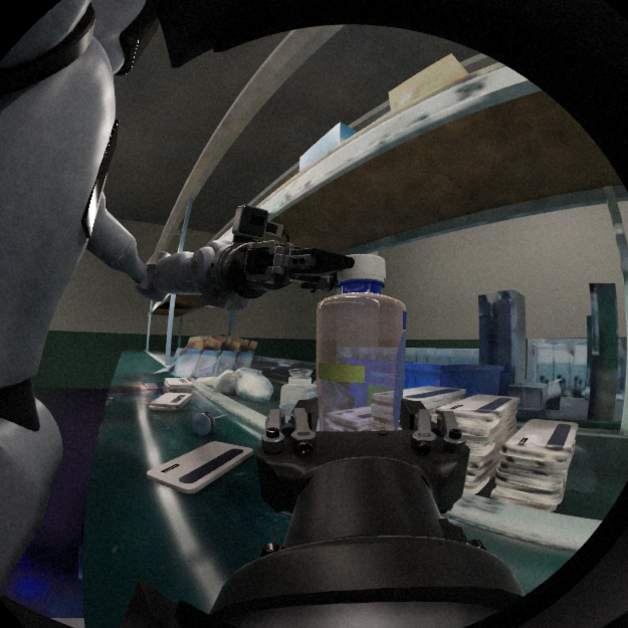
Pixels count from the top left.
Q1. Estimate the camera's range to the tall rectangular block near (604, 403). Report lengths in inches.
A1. Roughly 17.2in.

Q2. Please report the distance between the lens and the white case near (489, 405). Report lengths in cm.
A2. Roughly 32.8cm.

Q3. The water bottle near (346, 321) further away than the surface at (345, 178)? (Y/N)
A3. N.

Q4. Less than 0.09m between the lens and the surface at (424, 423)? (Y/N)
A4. N.

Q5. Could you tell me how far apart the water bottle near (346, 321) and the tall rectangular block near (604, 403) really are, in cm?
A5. Roughly 74.9cm.

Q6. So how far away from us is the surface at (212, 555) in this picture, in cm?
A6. Roughly 16.9cm.

